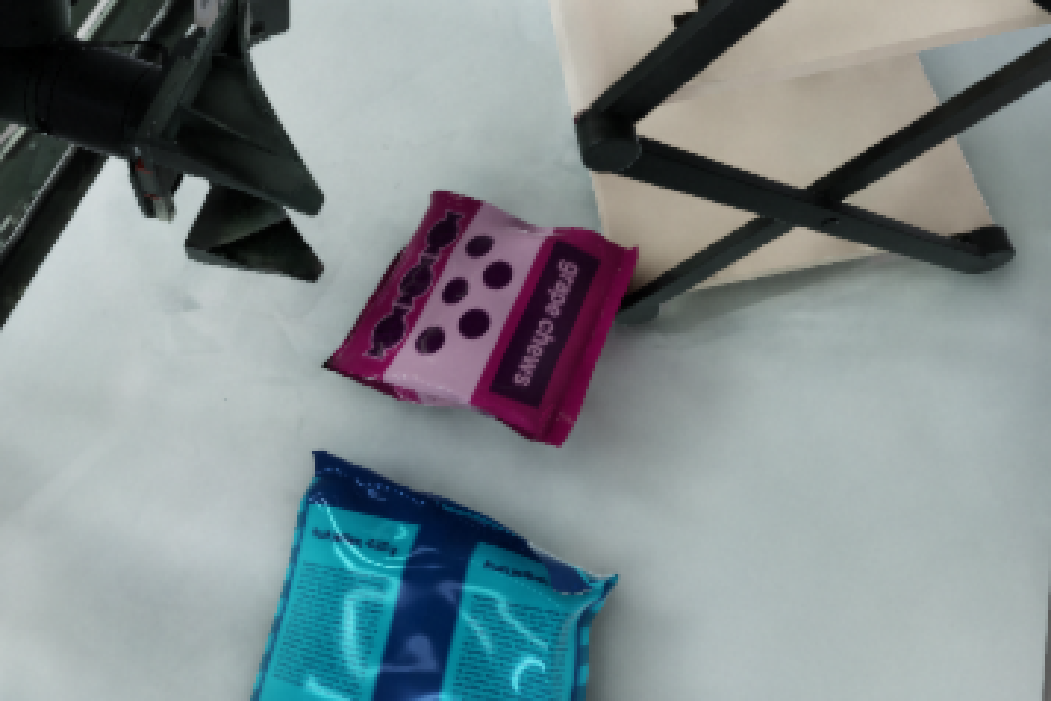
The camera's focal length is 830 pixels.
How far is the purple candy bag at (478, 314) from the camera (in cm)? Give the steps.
Real size ≈ 12.5 cm
Endpoints: (448, 406), (512, 215)
Size in pixels = √((512 - 448)² + (406 - 215)²) = 201 px
Distance = focal length × real size / size in pixels = 830 × 12.5 / 201 = 51.6 cm
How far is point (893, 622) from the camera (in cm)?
45.6
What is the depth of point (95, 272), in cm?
61.4
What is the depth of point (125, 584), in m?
0.510
